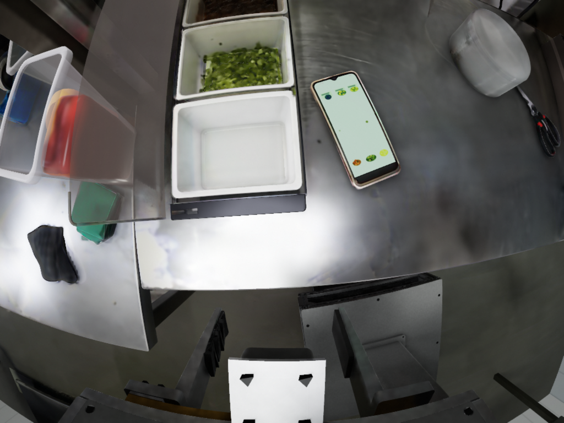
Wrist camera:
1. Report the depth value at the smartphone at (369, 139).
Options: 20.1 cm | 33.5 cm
33.5 cm
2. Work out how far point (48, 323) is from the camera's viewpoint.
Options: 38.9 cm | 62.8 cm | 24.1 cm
38.9 cm
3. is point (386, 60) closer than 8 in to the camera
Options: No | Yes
No
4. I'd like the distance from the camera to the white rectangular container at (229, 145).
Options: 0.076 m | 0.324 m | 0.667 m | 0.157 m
0.324 m
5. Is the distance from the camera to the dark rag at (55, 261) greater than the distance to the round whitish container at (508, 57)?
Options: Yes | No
Yes
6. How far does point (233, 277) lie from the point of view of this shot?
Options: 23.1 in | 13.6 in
13.6 in
